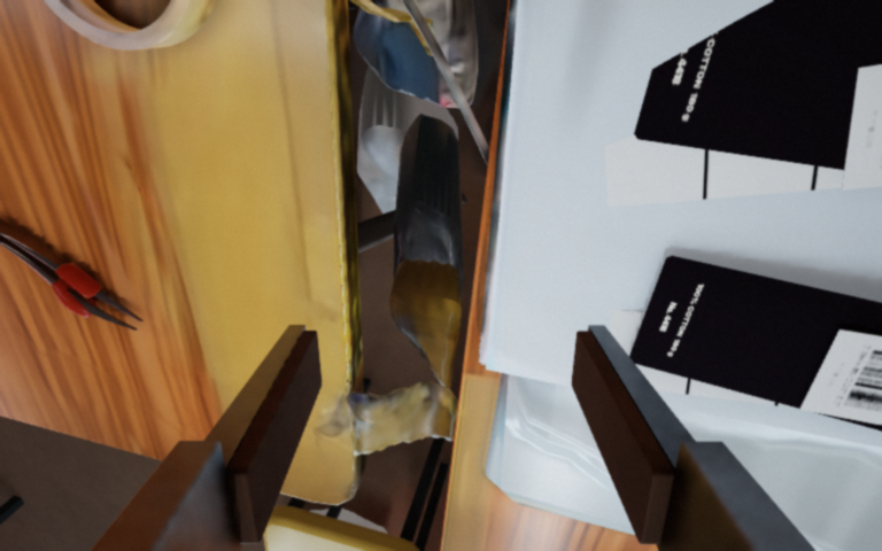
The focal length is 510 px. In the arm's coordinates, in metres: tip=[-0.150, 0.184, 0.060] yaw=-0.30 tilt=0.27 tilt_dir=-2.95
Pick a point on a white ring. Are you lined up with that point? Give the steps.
White ring: pixel (92, 21)
Going straight down, the gripper lands at: (499, 220)
Error right in the picture ≈ -0.178 m
Error up in the picture ≈ 0.067 m
Picture right, in the arm's axes = (cos(yaw), sin(yaw)) = (cos(-0.30), sin(-0.30)) = (0.955, -0.296)
Picture up, in the arm's axes = (-sin(yaw), cos(yaw)) = (0.296, 0.955)
Move = error right × picture right + error up × picture up = -0.178 × (0.955, -0.296) + 0.067 × (0.296, 0.955) = (-0.150, 0.117) m
Goal = tip + move = (-0.150, 0.184) + (-0.150, 0.117) = (-0.300, 0.301) m
Length of the move = √((-0.150)² + 0.117²) = 0.190 m
Lined up (within 0.02 m)? 0.190 ≥ 0.02, so no
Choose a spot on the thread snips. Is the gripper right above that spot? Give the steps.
Thread snips: pixel (62, 278)
Going straight down, the gripper lands at: (499, 220)
Error right in the picture ≈ -0.254 m
Error up in the picture ≈ -0.067 m
Picture right, in the arm's axes = (cos(yaw), sin(yaw)) = (cos(-0.30), sin(-0.30)) = (0.955, -0.296)
Picture up, in the arm's axes = (-sin(yaw), cos(yaw)) = (0.296, 0.955)
Move = error right × picture right + error up × picture up = -0.254 × (0.955, -0.296) + (-0.067) × (0.296, 0.955) = (-0.262, 0.011) m
Goal = tip + move = (-0.150, 0.184) + (-0.262, 0.011) = (-0.412, 0.195) m
Length of the move = √((-0.262)² + 0.011²) = 0.262 m
Lined up (within 0.02 m)? 0.262 ≥ 0.02, so no
